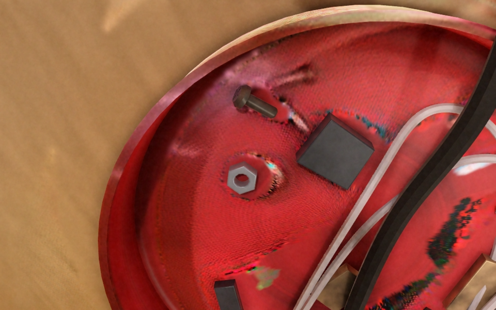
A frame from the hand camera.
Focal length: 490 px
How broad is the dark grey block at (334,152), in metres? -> 0.014
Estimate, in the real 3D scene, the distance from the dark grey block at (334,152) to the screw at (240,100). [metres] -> 0.023
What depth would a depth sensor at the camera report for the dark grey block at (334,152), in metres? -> 0.107
